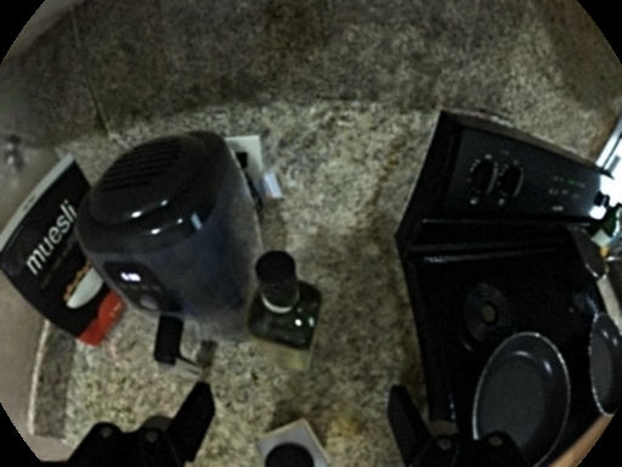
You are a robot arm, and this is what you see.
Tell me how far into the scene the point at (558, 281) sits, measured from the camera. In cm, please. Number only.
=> 42.5
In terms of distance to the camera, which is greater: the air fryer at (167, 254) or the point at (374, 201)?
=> point at (374, 201)
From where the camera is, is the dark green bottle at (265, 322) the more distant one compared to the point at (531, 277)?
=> No
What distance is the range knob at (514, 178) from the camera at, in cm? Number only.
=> 31.2
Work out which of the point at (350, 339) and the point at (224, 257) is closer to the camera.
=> point at (224, 257)
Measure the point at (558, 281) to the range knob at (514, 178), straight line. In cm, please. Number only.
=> 43.2
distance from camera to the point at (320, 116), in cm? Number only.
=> 35.3
